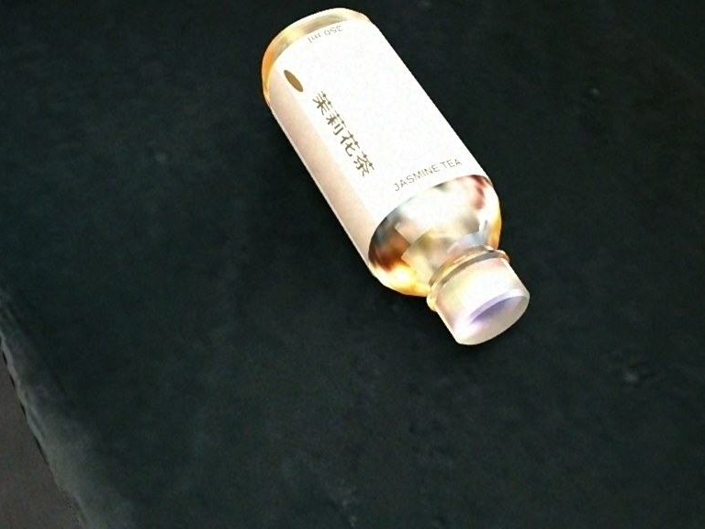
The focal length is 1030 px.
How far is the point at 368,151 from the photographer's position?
0.468 m

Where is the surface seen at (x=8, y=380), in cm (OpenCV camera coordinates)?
(-36.5, 12.3, 109.5)

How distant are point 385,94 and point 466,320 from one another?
0.116m

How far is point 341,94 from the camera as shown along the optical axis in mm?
485

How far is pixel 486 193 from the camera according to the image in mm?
463

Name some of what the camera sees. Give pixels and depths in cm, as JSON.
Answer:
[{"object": "drink bottle", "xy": [401, 233], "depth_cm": 45.4}]

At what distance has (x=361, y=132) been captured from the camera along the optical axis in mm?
473

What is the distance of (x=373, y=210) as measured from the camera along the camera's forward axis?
18.13 inches

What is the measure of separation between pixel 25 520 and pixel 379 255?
2.270 ft

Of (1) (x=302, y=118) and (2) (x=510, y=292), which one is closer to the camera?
(2) (x=510, y=292)

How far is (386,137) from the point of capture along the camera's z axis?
47.0cm

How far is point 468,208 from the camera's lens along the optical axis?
1.494 ft

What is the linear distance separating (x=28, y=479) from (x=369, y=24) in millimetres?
703

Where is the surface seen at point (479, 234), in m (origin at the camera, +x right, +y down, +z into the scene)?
(0.056, -0.013, 0.458)

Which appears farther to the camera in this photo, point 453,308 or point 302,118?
point 302,118

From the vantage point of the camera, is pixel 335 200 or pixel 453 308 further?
pixel 335 200

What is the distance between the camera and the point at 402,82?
492 millimetres

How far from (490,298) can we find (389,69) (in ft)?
0.415
